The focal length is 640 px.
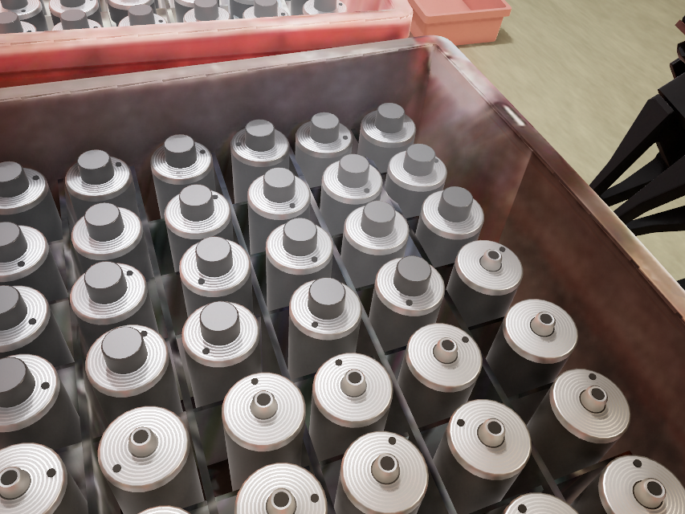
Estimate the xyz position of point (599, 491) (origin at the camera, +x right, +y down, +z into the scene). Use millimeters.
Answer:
(100, 91, 248)

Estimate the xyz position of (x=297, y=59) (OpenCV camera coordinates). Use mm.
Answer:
(-26, -112, 361)

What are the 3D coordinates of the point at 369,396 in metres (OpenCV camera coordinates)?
(0.011, 0.058, 0.263)

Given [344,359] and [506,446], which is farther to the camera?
[344,359]

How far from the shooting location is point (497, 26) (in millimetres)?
2075

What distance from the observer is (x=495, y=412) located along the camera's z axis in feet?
0.86

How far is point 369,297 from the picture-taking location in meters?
0.34

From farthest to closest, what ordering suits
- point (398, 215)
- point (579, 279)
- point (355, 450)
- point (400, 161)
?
point (400, 161) > point (398, 215) > point (579, 279) > point (355, 450)

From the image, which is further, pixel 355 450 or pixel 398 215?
pixel 398 215

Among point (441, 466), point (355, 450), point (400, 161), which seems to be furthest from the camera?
point (400, 161)

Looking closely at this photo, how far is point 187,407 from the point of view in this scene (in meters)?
0.27

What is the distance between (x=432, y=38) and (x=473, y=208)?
11.7cm

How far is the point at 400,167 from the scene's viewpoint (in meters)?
0.36

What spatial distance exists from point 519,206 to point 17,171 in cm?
26.2

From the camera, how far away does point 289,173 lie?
336 mm

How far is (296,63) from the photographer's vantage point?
0.36 meters

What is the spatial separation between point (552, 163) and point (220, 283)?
17.3cm

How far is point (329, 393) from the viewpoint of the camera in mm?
263

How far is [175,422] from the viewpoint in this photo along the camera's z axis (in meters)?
0.25

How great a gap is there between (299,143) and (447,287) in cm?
12.1

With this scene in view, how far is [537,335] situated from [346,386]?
0.09 metres

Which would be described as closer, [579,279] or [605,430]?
[605,430]

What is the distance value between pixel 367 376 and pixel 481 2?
7.087 feet
